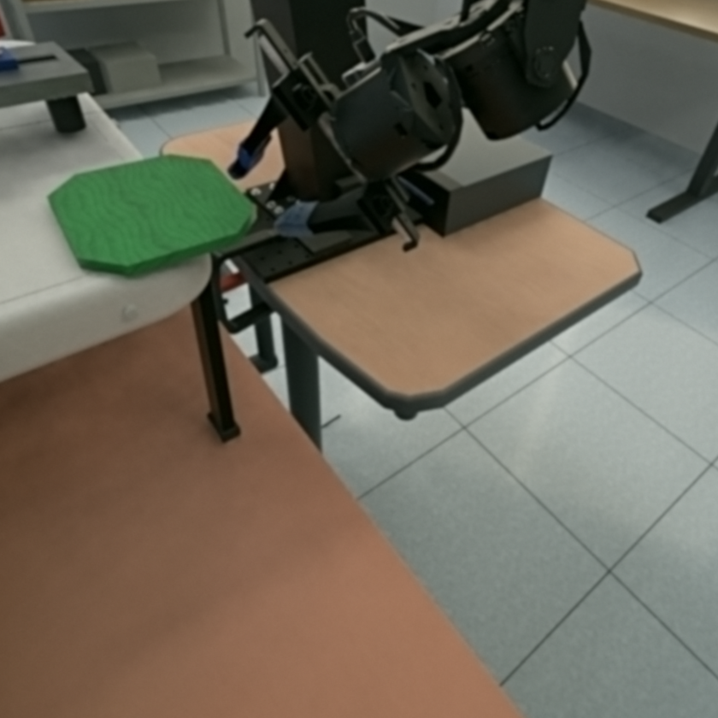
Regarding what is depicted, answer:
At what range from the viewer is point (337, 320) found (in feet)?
2.025

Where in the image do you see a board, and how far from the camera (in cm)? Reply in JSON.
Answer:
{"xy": [179, 204], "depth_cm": 39.2}

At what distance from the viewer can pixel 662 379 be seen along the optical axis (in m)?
1.561

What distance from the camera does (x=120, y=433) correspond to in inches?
21.26

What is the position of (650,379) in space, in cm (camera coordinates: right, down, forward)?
(86.6, 5.6, 155.8)

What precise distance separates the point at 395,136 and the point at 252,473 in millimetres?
336

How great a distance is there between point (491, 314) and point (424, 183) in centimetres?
21.4

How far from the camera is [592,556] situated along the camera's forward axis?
1.211 m

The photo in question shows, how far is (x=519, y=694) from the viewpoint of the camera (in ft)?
3.420

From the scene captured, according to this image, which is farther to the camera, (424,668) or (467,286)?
(467,286)

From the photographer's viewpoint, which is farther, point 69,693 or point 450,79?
point 69,693

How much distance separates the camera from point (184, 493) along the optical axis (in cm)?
49.9

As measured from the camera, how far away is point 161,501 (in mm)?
494

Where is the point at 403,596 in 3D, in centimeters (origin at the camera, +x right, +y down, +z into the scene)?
(3.7, 18.1, 44.1)

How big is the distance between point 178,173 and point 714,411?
5.208 feet

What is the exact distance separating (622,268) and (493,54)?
0.531 m

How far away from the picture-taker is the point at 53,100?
1.497 feet

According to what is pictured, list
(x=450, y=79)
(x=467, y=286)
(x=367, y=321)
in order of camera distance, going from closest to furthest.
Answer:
(x=450, y=79), (x=367, y=321), (x=467, y=286)
